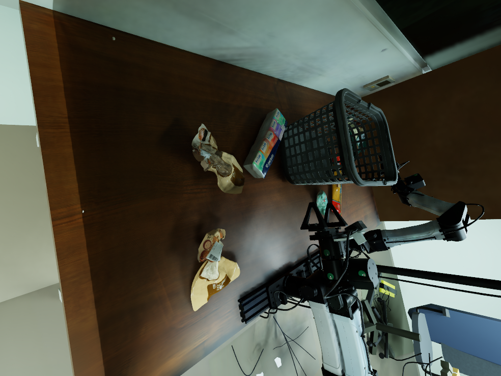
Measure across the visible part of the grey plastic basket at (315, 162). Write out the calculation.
True size ≈ 27.7 cm
Edge pixels: (336, 92), (338, 183)
Size in the image = √((338 - 336)² + (183 - 92)²) = 91 px
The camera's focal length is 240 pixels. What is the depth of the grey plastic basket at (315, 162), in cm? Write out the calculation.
Distance = focal length · true size / size in the image = 240 · 27.7 / 91 = 73.1 cm
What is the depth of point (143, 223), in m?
0.535
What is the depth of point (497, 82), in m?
1.099
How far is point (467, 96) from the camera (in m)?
1.171
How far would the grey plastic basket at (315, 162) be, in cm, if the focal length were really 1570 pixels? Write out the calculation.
Distance = focal length · true size / size in the image = 1570 · 27.7 / 91 = 477.9 cm
